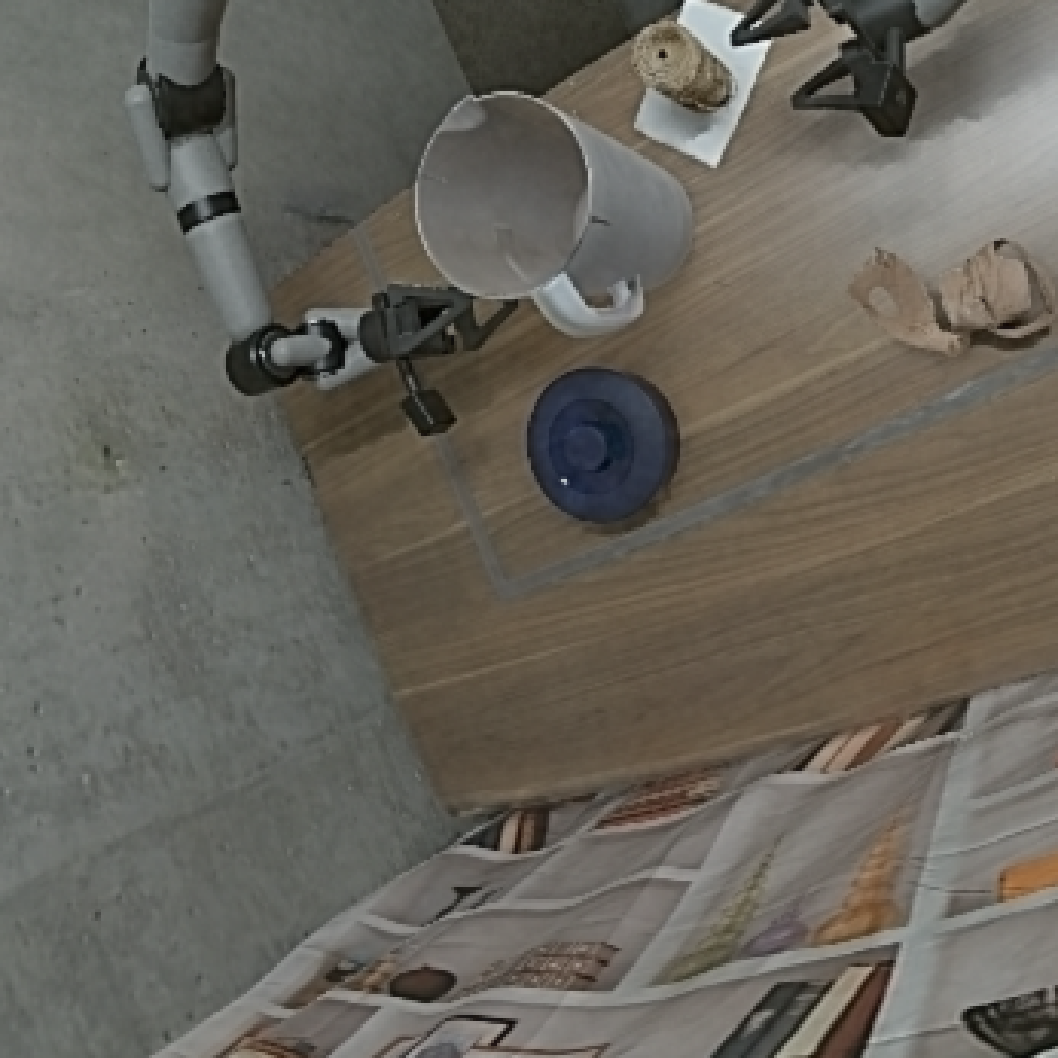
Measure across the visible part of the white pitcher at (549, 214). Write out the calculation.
Real size: about 15.4 cm
Edges: (504, 298), (594, 131)
Size in the image = sqrt((594 - 504)^2 + (298 - 131)^2) = 190 px
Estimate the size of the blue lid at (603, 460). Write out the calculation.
Real size: about 15.6 cm
Edges: (603, 368), (603, 524)
Size in the image = 524 - 368 = 156 px
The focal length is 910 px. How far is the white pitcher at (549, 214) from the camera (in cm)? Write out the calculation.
Distance = focal length * real size / size in the image = 910 * 15.4 / 190 = 73.8 cm
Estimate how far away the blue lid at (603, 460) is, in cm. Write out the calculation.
Distance = focal length * real size / size in the image = 910 * 15.6 / 156 = 91.0 cm
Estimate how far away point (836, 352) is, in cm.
80.6
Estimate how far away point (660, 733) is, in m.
0.953
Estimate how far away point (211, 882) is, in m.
0.850
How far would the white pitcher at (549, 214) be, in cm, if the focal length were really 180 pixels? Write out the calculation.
Distance = focal length * real size / size in the image = 180 * 15.4 / 190 = 14.6 cm
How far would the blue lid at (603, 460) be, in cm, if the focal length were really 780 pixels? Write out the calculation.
Distance = focal length * real size / size in the image = 780 * 15.6 / 156 = 78.0 cm
